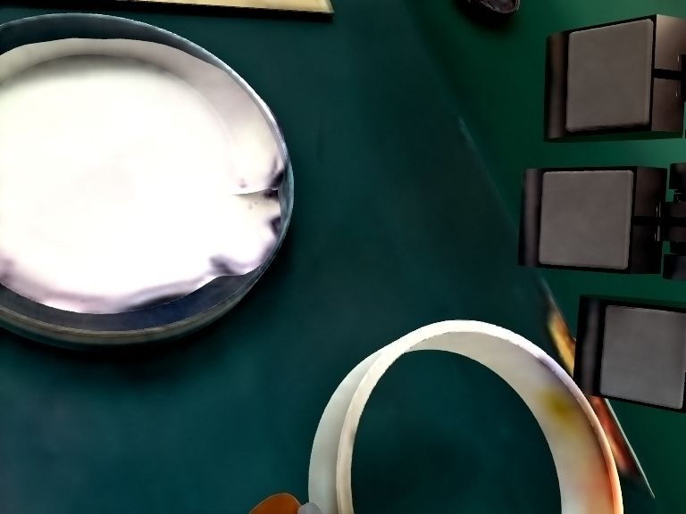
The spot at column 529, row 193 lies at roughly 16.5cm from the camera.
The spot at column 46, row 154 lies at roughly 18.4cm from the camera.
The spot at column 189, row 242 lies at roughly 19.1cm from the camera.
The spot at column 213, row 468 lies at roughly 17.4cm from the camera.
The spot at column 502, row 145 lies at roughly 28.6cm from the camera.
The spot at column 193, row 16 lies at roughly 24.0cm from the camera.
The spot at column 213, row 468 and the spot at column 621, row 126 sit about 15.2cm from each other.
